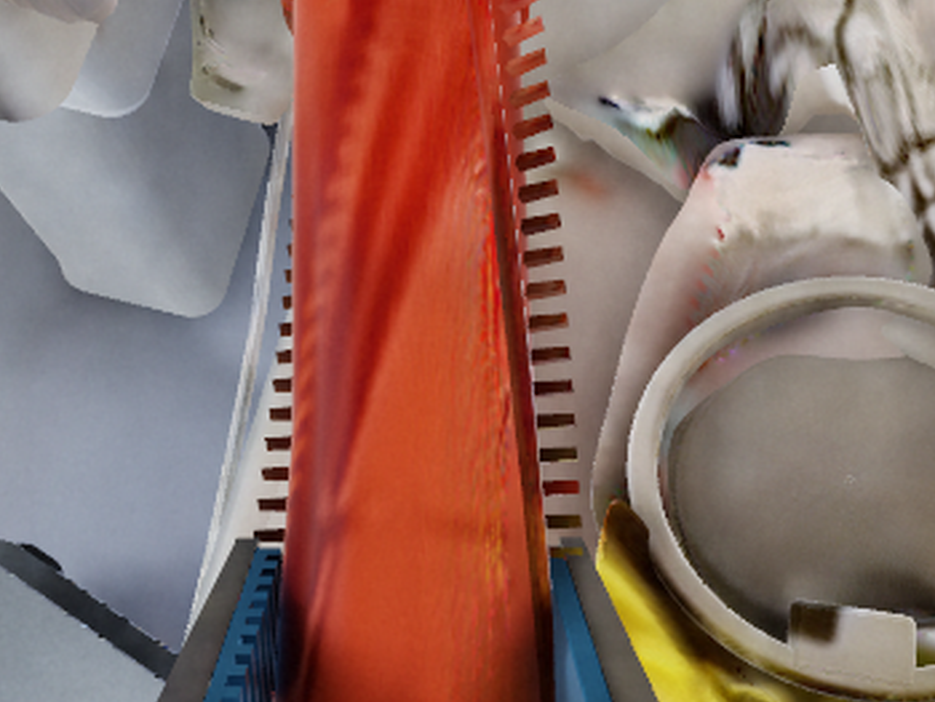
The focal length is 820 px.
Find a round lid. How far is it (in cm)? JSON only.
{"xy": [920, 489], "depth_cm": 17.9}
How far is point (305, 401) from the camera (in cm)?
11.9
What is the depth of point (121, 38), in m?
0.375
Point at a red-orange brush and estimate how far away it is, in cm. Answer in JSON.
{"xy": [391, 28], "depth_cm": 12.0}
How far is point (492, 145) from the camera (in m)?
0.121
